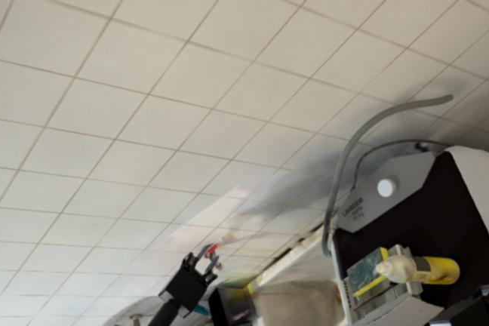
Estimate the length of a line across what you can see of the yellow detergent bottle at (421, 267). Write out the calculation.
Physical span ~ 5.3 cm
Edges: (421, 282), (422, 257)
Span in the image = sqrt((422 - 421)**2 + (282 - 257)**2) = 25 px
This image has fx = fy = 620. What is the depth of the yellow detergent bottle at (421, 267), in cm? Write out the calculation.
Depth = focal length * physical span / span in the image = 620 * 5.3 / 25 = 131.4 cm
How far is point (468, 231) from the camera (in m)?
1.38
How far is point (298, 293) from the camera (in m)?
2.27
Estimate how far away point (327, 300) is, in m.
2.25
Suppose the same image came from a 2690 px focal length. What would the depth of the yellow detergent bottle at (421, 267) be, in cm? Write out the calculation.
Depth = focal length * physical span / span in the image = 2690 * 5.3 / 25 = 570.3 cm
